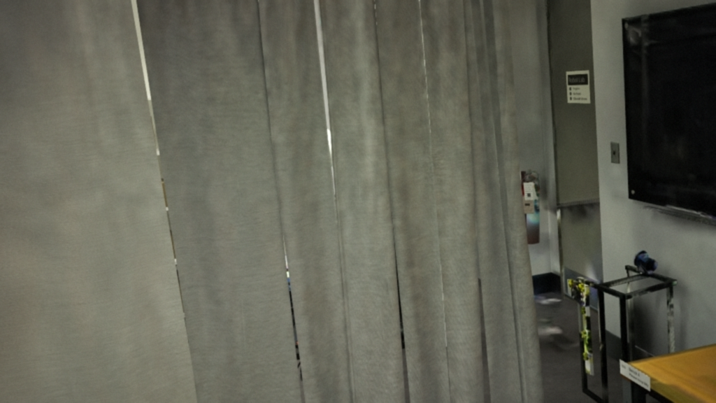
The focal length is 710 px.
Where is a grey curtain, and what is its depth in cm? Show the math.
Position in the image: (213, 62)
Opposite edges: (169, 216), (521, 185)
Size in pixels = √((521 - 169)² + (216 - 185)²) = 353 px
Actual size ≈ 101.6 cm
Distance = focal length · actual size / size in pixels = 710 · 101.6 / 353 = 204.4 cm
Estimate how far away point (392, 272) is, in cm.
205.9
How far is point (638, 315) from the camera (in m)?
3.809
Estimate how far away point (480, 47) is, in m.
2.127
